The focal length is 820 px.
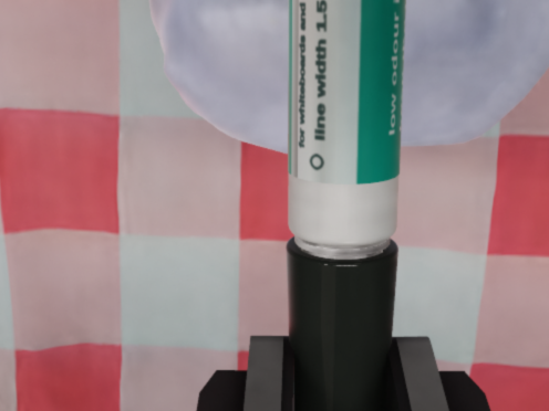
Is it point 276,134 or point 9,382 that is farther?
point 9,382

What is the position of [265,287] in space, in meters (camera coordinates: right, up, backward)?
(-0.003, -0.028, -0.284)

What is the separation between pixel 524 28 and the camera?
0.499ft

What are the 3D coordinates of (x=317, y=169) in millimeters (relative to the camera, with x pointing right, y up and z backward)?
(6, 5, -110)

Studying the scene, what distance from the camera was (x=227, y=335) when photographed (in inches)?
11.40

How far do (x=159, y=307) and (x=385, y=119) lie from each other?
193 millimetres

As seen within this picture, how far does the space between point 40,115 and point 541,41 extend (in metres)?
0.171

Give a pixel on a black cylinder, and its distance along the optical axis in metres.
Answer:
(329,376), 0.118 metres

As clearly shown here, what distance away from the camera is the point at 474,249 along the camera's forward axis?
27.7 cm

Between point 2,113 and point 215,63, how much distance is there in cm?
13.1

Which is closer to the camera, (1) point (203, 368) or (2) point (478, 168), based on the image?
(2) point (478, 168)

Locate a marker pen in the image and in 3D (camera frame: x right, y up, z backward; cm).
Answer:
(350,120), at (1.0, 1.1, -10.7)

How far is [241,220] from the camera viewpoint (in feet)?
0.910

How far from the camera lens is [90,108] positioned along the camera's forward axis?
0.267 metres

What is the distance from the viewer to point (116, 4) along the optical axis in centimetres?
25.8

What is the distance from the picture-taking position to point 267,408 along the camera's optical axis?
0.111 metres

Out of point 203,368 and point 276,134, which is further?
point 203,368

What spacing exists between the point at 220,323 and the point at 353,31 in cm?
19.7

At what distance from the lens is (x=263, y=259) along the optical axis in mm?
282
